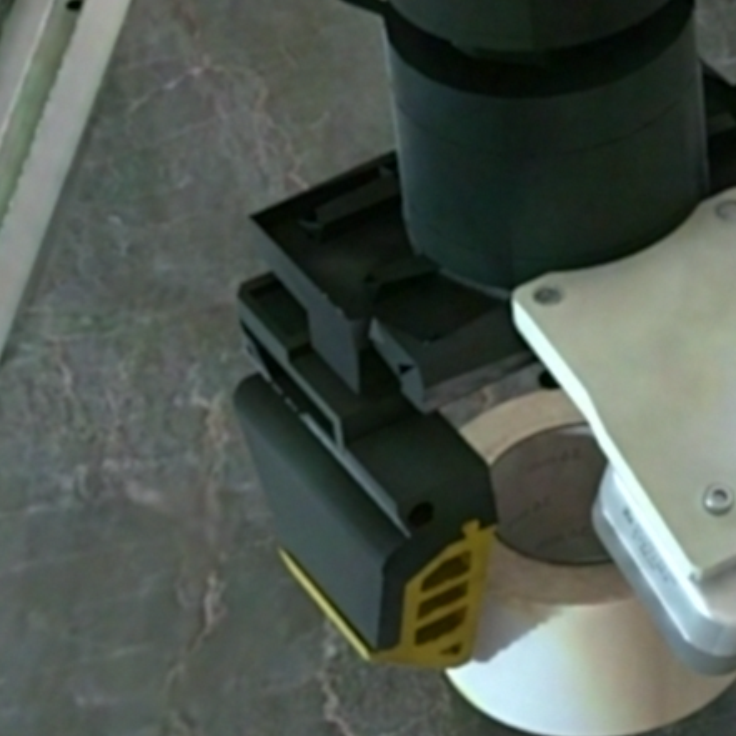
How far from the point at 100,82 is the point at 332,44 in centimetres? About 5.8 centimetres
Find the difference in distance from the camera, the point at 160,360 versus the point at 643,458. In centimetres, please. About 23.2 centimetres
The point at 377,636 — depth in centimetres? About 82.9 centimetres
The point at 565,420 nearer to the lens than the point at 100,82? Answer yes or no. Yes
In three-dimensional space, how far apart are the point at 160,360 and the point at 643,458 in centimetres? About 25.1 centimetres
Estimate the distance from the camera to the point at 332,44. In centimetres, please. About 108.2 centimetres
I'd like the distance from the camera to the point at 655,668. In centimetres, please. About 86.0 centimetres
